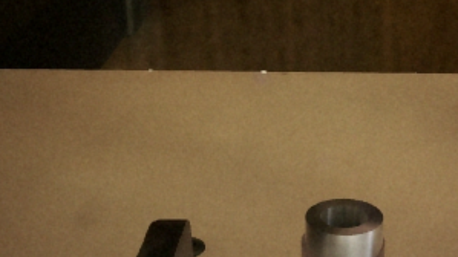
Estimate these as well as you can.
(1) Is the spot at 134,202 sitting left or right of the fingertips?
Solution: left
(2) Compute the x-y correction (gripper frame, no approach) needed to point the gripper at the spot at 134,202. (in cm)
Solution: left by 6.6 cm, down by 4.1 cm
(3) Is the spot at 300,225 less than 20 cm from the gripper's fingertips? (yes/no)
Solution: yes
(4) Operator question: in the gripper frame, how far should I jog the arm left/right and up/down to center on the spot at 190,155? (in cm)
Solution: left by 5.3 cm, down by 4.0 cm
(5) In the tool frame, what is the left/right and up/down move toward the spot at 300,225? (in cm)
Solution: left by 0.9 cm, down by 4.3 cm
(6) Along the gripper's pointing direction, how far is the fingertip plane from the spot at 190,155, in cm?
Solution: 15.5 cm
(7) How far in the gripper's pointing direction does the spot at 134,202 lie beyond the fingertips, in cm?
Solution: 11.5 cm
